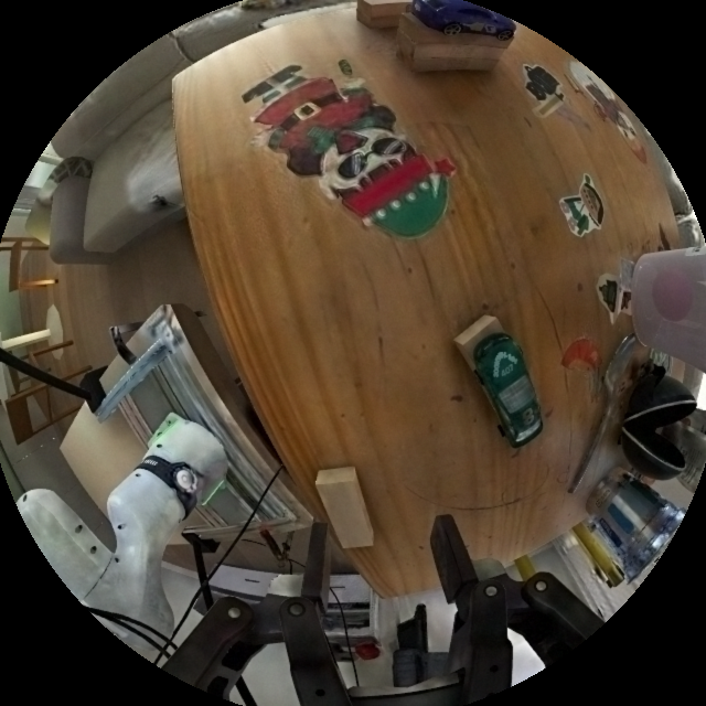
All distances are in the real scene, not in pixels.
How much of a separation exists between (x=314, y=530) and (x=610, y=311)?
24.5 centimetres

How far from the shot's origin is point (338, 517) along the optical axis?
0.493 ft

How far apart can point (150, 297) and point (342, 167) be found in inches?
57.90

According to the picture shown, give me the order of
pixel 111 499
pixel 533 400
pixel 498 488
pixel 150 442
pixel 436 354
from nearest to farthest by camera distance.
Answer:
pixel 533 400 → pixel 436 354 → pixel 498 488 → pixel 111 499 → pixel 150 442

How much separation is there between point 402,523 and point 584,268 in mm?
237

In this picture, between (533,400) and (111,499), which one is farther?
(111,499)

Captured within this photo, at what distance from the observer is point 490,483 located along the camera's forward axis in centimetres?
15.9

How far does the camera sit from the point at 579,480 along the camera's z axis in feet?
0.505

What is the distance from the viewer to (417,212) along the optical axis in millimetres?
121

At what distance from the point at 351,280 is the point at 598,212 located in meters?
0.204

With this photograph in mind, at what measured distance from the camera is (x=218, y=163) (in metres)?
0.115

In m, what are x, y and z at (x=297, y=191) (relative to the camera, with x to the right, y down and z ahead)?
(-0.031, -0.090, 0.120)

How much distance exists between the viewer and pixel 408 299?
0.132 meters

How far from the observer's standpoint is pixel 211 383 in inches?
17.88

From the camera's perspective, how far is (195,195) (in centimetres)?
12.0

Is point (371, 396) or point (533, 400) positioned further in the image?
point (371, 396)

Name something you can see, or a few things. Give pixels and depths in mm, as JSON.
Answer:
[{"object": "metal utensil", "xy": [617, 365], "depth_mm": 132}, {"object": "green toy car", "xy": [512, 408], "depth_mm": 109}, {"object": "wooden block", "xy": [335, 483], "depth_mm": 143}, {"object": "metal drinking cup", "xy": [608, 485], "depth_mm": 147}, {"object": "yellow bar", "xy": [581, 528], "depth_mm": 692}]

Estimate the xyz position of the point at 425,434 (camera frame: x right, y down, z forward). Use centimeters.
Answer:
(4.5, 5.1, 15.0)
